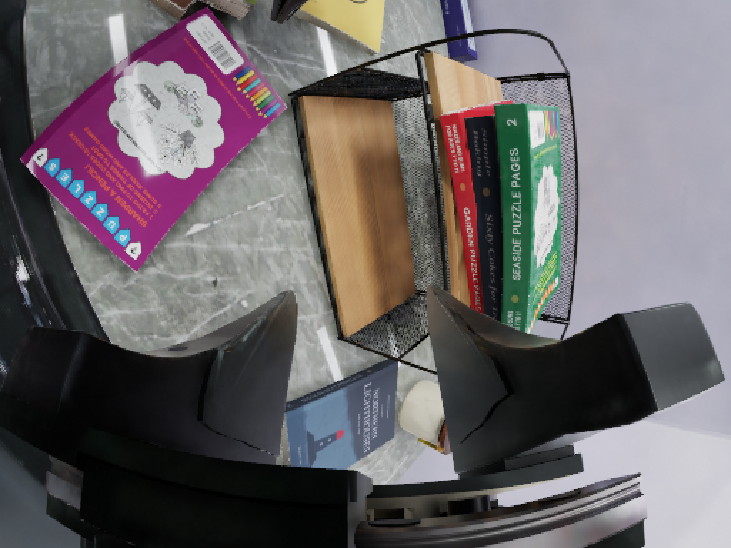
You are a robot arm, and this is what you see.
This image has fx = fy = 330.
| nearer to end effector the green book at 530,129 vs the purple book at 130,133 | the green book |
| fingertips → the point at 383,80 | 25 centimetres |
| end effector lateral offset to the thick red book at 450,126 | right by 6 centimetres |
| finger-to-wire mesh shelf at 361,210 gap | 26 centimetres |
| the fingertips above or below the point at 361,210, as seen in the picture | below |
